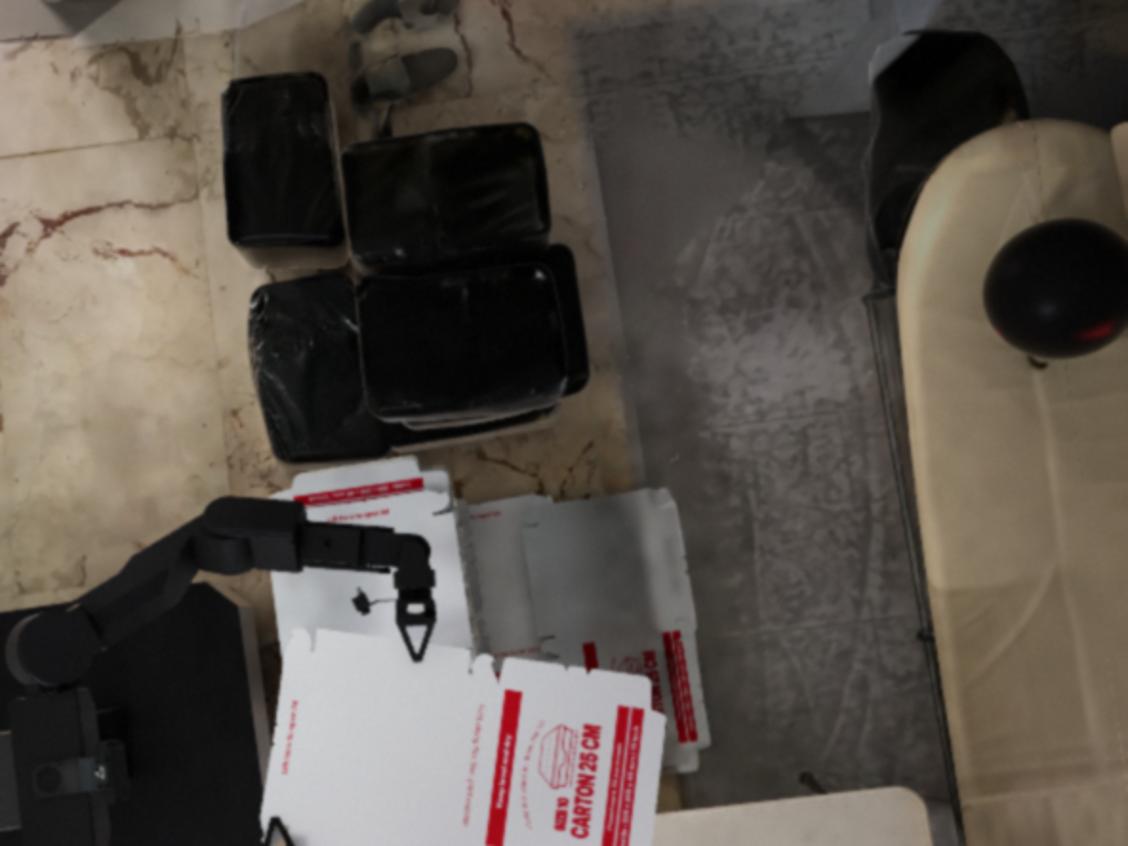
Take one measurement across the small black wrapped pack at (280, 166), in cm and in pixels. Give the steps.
Physical size: about 43.0 cm
Edges: (271, 74), (291, 268)
Apparent size = sqrt((291 - 271)^2 + (268 - 74)^2) = 195 px
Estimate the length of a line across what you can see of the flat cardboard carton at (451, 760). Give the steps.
Physical size: about 63.5 cm
Edges: (274, 735), (656, 789)
Apparent size = sqrt((656 - 274)^2 + (789 - 735)^2) = 386 px
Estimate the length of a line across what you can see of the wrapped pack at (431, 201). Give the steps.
Physical size: about 38.8 cm
Edges: (345, 211), (548, 189)
Apparent size = sqrt((548 - 345)^2 + (211 - 189)^2) = 204 px
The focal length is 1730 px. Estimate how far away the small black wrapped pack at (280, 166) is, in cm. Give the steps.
Distance = focal length * physical size / apparent size = 1730 * 43.0 / 195 = 381.5 cm
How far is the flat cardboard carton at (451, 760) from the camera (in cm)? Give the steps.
Distance = focal length * physical size / apparent size = 1730 * 63.5 / 386 = 284.6 cm
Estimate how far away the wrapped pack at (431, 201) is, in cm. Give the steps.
Distance = focal length * physical size / apparent size = 1730 * 38.8 / 204 = 329.0 cm
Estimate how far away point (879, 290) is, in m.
3.77
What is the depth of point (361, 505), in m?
3.34
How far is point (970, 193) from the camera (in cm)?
344.2
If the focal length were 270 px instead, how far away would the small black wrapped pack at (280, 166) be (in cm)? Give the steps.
Distance = focal length * physical size / apparent size = 270 * 43.0 / 195 = 59.5 cm
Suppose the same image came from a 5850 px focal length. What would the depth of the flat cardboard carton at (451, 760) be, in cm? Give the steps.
Distance = focal length * physical size / apparent size = 5850 * 63.5 / 386 = 962.4 cm
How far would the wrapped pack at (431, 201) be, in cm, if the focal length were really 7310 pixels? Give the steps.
Distance = focal length * physical size / apparent size = 7310 * 38.8 / 204 = 1390.3 cm
